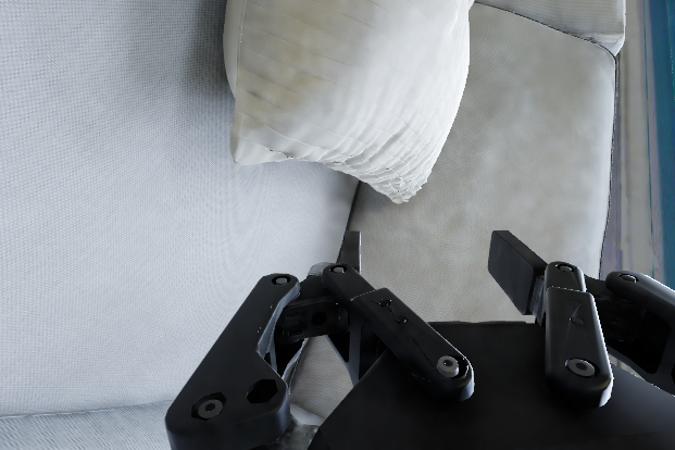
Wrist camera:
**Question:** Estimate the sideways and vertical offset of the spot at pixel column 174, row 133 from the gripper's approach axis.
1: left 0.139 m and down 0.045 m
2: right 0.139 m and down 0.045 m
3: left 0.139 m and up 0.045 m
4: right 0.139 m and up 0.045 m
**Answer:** 3

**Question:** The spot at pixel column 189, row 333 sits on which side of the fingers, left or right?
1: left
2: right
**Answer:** 1

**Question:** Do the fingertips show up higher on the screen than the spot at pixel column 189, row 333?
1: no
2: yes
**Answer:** 2

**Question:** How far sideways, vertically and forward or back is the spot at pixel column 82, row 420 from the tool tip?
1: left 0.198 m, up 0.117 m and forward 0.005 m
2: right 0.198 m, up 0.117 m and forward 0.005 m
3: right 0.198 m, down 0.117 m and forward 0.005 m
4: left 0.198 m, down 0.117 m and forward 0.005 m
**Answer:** 4

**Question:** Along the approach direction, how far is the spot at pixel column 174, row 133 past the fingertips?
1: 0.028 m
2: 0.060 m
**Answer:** 2

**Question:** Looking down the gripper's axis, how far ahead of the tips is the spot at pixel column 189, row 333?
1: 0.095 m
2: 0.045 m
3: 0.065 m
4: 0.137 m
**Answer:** 3

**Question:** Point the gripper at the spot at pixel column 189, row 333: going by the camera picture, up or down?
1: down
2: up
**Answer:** 1

